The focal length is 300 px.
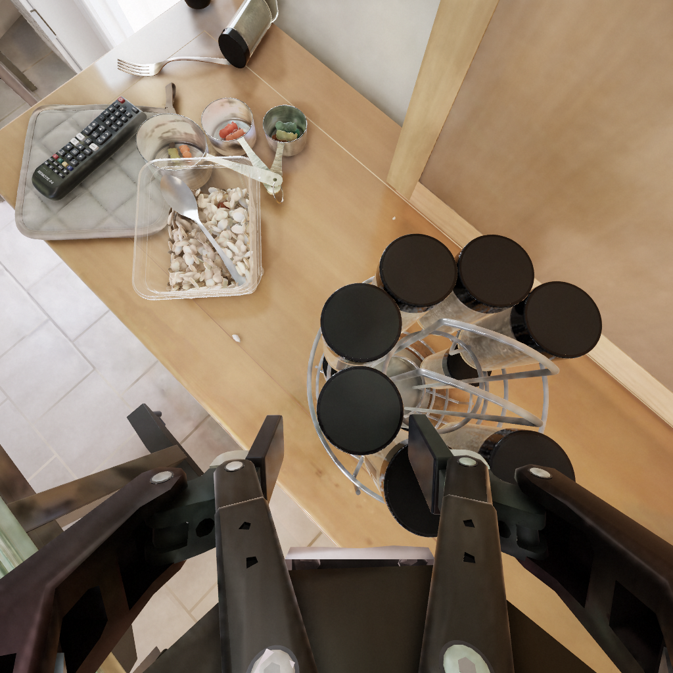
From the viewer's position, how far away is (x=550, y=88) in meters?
0.240

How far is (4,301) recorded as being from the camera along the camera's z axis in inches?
50.81

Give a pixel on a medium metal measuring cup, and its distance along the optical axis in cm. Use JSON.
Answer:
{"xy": [220, 113], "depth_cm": 44.4}

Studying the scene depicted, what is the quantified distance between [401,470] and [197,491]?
97mm

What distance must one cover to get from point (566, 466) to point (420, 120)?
0.355m

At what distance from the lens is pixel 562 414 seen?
391 millimetres

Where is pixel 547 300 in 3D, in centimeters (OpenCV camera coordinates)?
(11.8, -2.0, 17.0)

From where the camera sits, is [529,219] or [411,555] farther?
[529,219]

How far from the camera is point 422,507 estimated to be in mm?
147

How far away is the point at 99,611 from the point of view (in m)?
0.065

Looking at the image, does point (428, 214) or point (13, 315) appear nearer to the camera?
point (428, 214)

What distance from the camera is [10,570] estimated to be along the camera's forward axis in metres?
0.447

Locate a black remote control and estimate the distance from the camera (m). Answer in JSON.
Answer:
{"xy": [105, 129], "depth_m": 0.410}

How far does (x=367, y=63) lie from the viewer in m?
0.459

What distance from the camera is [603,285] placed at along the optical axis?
0.323 metres

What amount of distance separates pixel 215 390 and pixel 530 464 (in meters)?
0.362

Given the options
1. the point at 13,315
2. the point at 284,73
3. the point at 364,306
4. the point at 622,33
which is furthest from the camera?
the point at 13,315

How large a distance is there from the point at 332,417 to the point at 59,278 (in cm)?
168.6

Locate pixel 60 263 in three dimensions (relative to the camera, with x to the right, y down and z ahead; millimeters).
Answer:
(-1199, -315, 1323)
